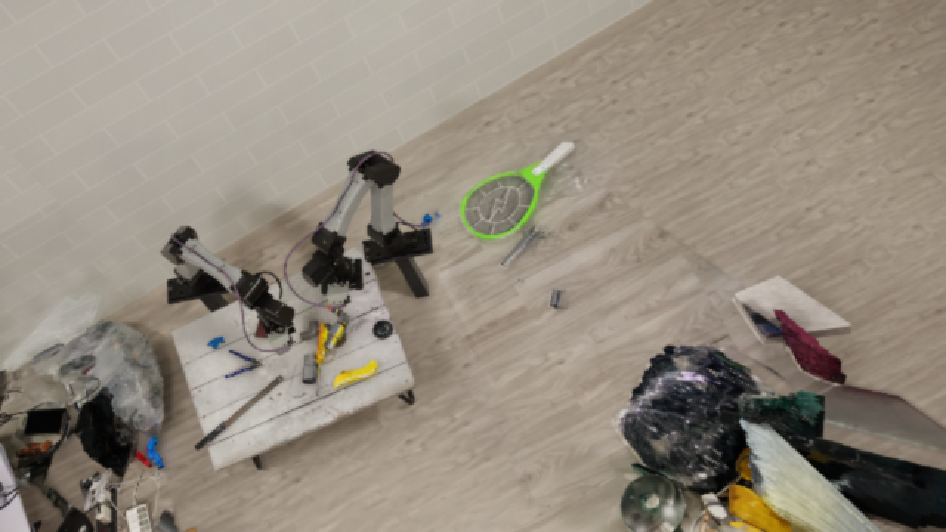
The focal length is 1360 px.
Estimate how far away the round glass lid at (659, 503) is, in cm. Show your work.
Real span ≈ 17.5 cm
Endpoints: (620, 503), (685, 503)
Apparent span = 685 − 620 = 65 px
Distance = focal length × real span ÷ apparent span = 1360 × 17.5 ÷ 65 = 366.2 cm
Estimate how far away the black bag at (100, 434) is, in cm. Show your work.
Real span ≈ 25.9 cm
Endpoints: (85, 403), (122, 477)
Apparent span = √((122 − 85)² + (477 − 403)²) = 83 px
Distance = focal length × real span ÷ apparent span = 1360 × 25.9 ÷ 83 = 424.4 cm
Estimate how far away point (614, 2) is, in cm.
452.4
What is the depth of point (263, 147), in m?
4.22
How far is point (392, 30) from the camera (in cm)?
409.1
